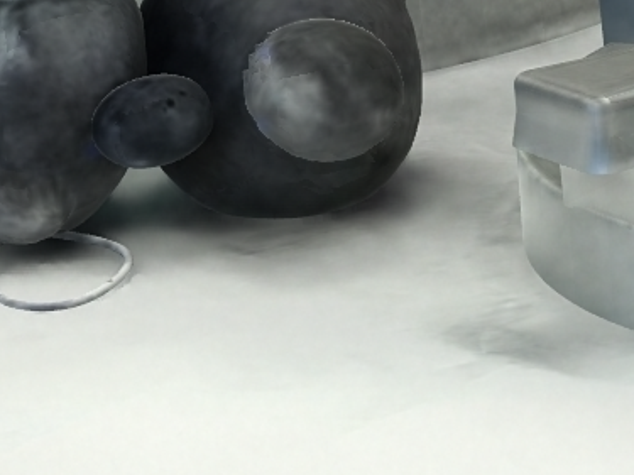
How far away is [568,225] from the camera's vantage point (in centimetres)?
54.3

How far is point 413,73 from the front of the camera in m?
0.58

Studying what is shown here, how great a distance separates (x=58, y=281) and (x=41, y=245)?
0.01 m

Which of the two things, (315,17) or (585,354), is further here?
(315,17)

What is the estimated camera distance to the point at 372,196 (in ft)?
1.95

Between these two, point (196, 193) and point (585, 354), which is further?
point (196, 193)

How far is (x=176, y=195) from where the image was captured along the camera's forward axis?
23.72 inches

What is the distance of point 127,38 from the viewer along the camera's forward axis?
58.3 centimetres

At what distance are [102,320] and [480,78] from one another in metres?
0.09

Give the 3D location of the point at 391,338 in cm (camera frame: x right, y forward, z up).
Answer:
(0.8, 54.1, -1.1)

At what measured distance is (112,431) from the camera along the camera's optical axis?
0.52m

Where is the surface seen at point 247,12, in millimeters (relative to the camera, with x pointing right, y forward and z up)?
(-8, 578, 25)

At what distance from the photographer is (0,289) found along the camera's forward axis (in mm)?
574

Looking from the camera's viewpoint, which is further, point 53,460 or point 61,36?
point 61,36

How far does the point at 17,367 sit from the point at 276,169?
0.05 metres

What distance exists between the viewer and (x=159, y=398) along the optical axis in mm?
531

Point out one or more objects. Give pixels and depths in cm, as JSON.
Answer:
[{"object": "gray plushy", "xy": [210, 66], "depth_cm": 57.9}]
